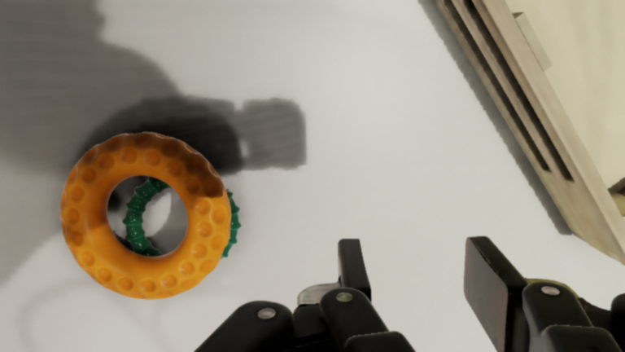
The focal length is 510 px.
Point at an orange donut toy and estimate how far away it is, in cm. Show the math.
Position in the image: (155, 279)
Edges: (60, 215), (230, 215)
Apparent size = 230 - 60 = 170 px
True size ≈ 8.5 cm
Depth = focal length × true size / apparent size = 510 × 8.5 / 170 = 25.5 cm
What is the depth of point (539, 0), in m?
0.287
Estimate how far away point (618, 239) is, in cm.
27.9
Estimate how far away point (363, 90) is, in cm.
28.6
